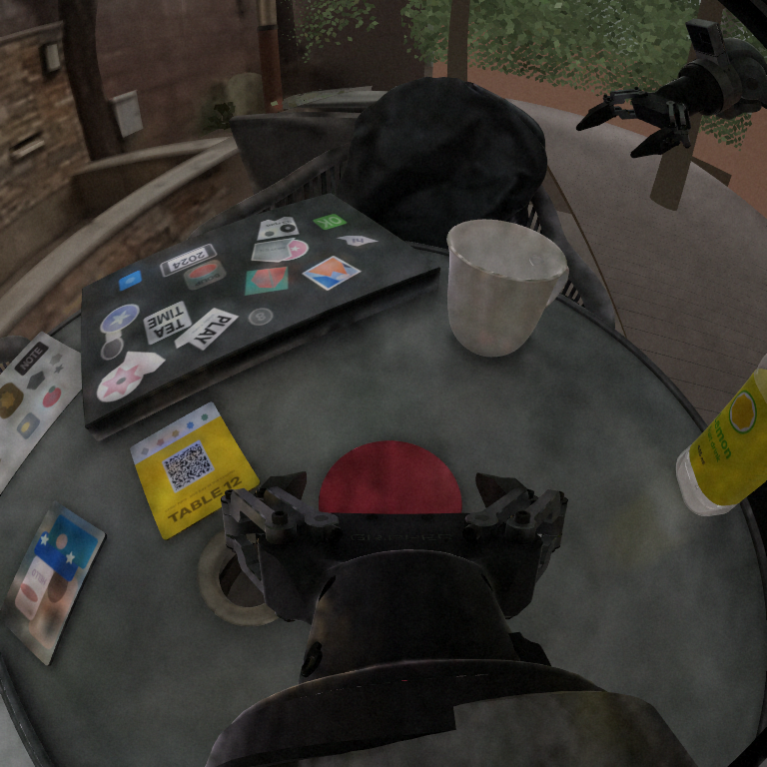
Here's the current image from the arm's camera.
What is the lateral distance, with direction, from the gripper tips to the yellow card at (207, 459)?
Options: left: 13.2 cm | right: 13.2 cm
left: 13.2 cm
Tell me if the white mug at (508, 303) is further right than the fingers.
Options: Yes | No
Yes
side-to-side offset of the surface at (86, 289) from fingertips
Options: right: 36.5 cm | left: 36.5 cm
left: 36.5 cm
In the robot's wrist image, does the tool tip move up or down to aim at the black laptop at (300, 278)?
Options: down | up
up
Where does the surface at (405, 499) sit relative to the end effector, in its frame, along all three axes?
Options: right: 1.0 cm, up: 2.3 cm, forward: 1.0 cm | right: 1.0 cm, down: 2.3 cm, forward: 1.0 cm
right: 1.0 cm, down: 2.3 cm, forward: 1.0 cm
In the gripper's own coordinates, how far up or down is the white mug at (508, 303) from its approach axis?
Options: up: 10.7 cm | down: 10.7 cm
up: 10.7 cm
